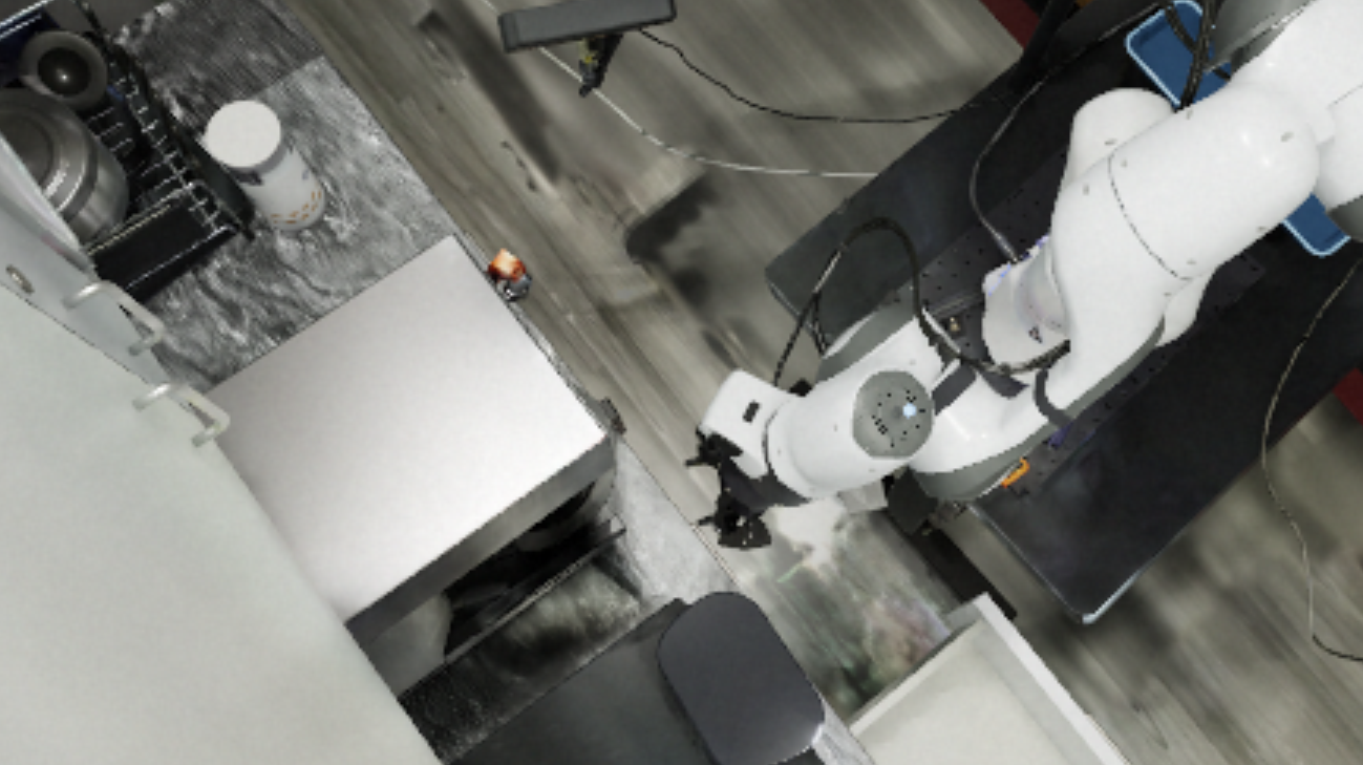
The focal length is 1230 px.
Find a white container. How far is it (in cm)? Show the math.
Position in the image: (234, 140)
Edges: (242, 188), (295, 145)
Apparent size = √((295 − 242)² + (188 − 145)²) = 68 px
Actual size ≈ 7.3 cm
Depth = focal length × actual size / apparent size = 1230 × 7.3 / 68 = 132.0 cm
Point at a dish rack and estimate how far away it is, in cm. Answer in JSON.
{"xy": [130, 247], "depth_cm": 131.1}
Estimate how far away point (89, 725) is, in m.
0.393
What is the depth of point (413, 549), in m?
0.945
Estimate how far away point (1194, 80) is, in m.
0.861
